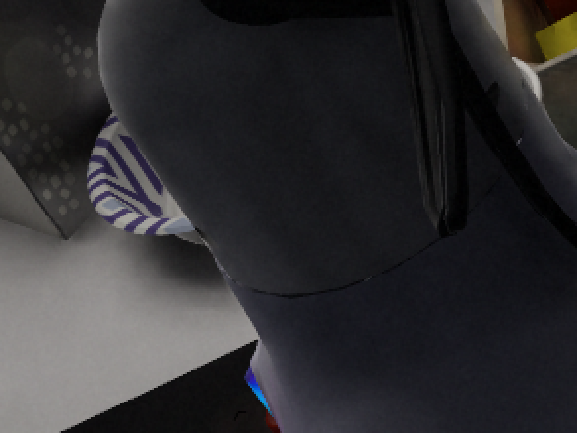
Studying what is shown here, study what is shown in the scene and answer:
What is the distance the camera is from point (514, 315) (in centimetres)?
125.6

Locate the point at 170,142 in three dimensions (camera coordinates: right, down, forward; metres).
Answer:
(-0.035, -0.022, 1.230)

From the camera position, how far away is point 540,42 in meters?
1.83

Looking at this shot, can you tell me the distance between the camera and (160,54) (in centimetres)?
121.9

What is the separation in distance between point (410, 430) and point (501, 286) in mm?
51

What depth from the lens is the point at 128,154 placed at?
1.93m

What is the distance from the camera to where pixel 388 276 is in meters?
1.25

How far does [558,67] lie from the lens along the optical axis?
1762 millimetres

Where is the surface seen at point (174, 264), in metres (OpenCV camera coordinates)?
(-0.052, 0.022, 1.904)

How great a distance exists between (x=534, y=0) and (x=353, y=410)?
0.64 metres

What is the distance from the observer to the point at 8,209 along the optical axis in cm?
197.9

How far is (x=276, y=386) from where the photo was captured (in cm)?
131.4

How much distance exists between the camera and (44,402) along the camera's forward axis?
6.154ft

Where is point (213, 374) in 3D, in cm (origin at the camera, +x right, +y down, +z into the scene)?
(-2.8, 5.9, 157.4)

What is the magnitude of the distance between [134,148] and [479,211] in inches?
27.56
